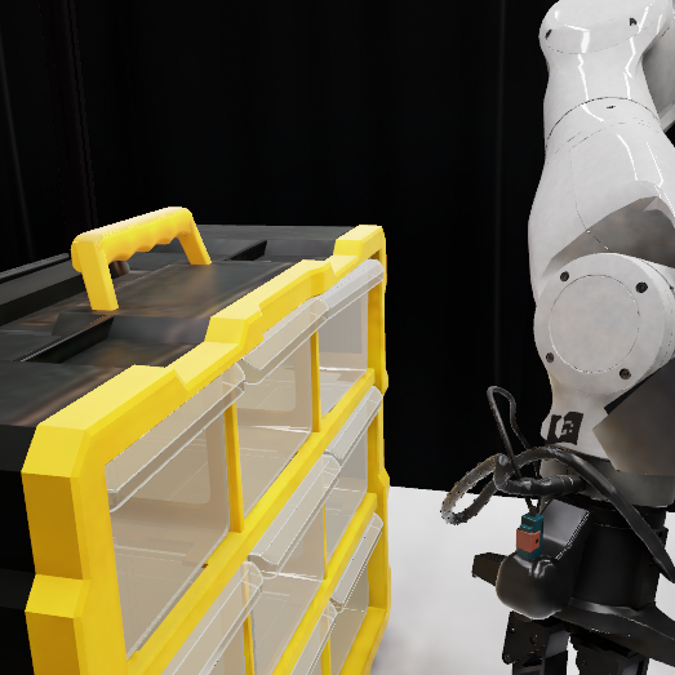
(1) Camera-wise, the spot at pixel (160,355) or the spot at pixel (489,3), which is closer?
Solution: the spot at pixel (160,355)
(2) Compared to the spot at pixel (322,245), how much farther from the lens is the spot at pixel (381,133) (m)?
Solution: 1.50 meters
(3) Could you tell me how far apart the spot at pixel (331,80) and the spot at pixel (225,74) really are (m)?
Solution: 0.29 meters
(4) What is the depth value of the spot at pixel (331,80) (m)?
Solution: 2.06 meters
(5) distance from camera to the spot at pixel (200,49) (m)?
Solution: 2.18 meters
